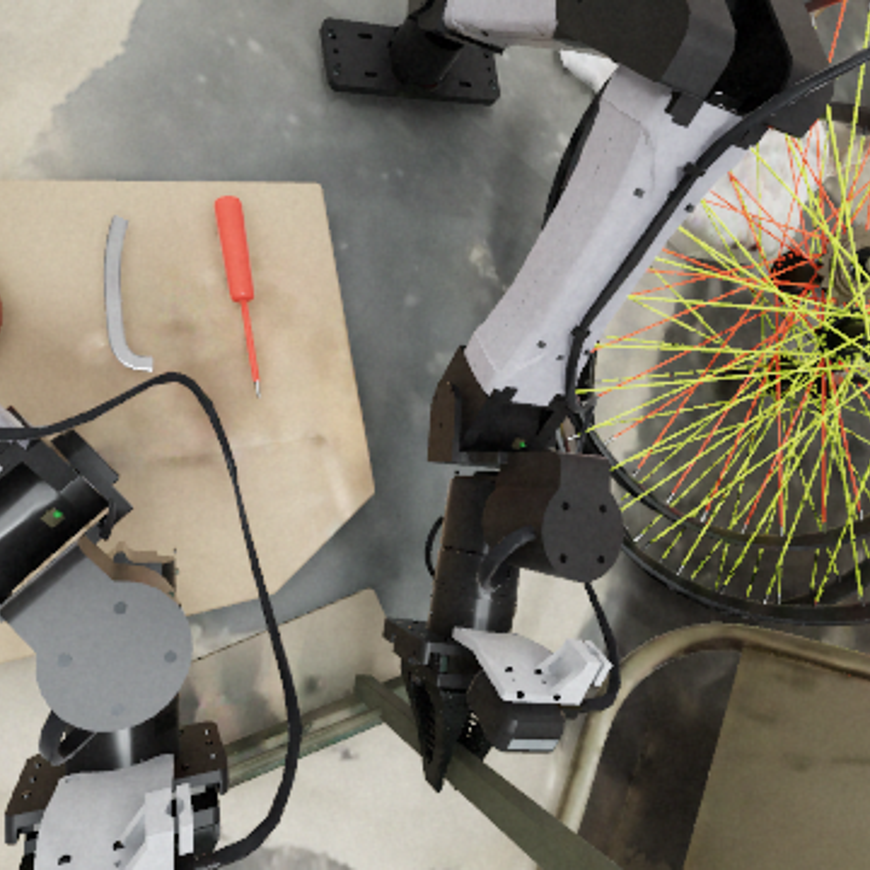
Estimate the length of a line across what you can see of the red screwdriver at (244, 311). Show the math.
Actual size: about 17.5 cm
Endpoints: (226, 196), (259, 398)
Apparent size = sqrt((259 - 226)^2 + (398 - 196)^2) = 205 px
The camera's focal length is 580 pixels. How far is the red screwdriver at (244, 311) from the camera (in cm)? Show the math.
Distance = focal length * actual size / apparent size = 580 * 17.5 / 205 = 49.5 cm
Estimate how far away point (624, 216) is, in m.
0.291
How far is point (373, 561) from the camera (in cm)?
56.3
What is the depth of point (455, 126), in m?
0.645
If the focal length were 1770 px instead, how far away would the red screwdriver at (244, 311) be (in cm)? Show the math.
Distance = focal length * actual size / apparent size = 1770 * 17.5 / 205 = 151.1 cm
